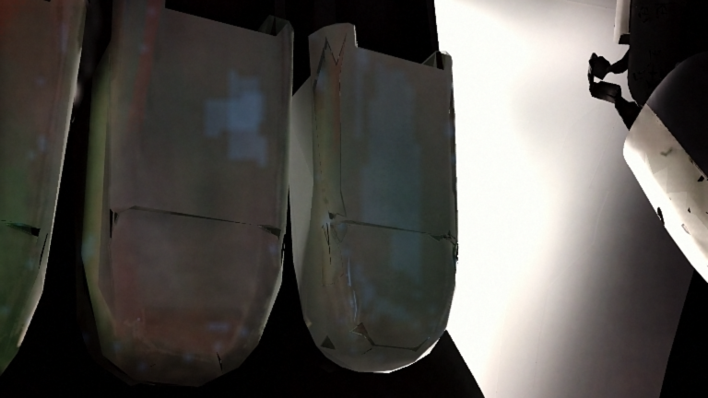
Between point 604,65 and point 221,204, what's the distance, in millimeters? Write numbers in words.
one hundred forty-six millimetres
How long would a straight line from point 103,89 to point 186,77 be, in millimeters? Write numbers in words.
seven millimetres
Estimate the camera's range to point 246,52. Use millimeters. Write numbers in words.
sixty-eight millimetres
